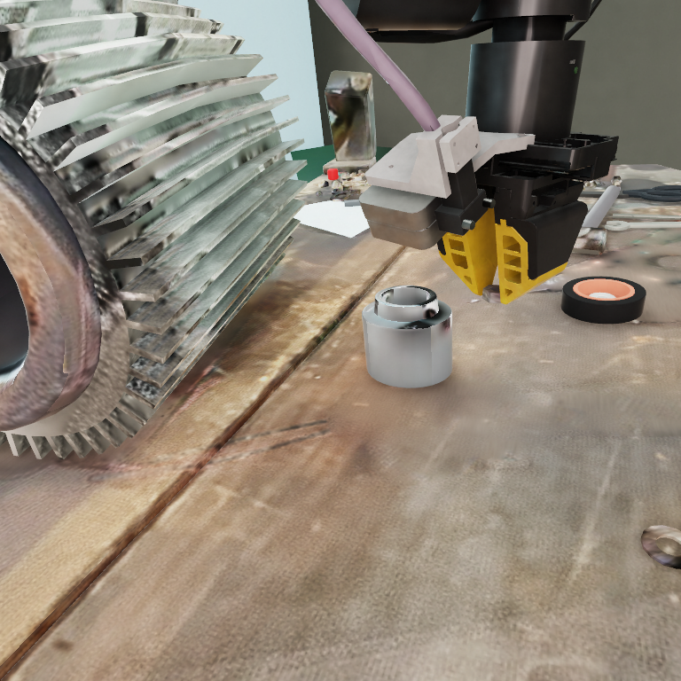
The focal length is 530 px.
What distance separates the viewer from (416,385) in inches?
16.70

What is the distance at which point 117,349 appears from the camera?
0.32 m

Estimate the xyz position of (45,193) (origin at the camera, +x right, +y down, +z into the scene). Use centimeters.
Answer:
(-15.0, -7.5, 27.0)

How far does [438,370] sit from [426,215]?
19.8cm

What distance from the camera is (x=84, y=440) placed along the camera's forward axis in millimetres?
386

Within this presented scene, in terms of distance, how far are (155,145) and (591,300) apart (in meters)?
0.39

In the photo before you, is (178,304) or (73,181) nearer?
(73,181)

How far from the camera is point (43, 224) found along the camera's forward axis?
26.8 centimetres

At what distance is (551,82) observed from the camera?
260 millimetres

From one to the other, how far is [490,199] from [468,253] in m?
0.08

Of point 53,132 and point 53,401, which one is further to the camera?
point 53,401

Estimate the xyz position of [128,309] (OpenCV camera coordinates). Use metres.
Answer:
(-0.121, -0.018, 0.301)

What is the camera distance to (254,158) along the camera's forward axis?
1.448ft

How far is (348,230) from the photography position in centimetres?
81.8

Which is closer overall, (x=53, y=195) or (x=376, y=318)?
(x=53, y=195)

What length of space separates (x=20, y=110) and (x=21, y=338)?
0.18m

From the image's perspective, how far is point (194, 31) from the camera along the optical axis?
0.43 m
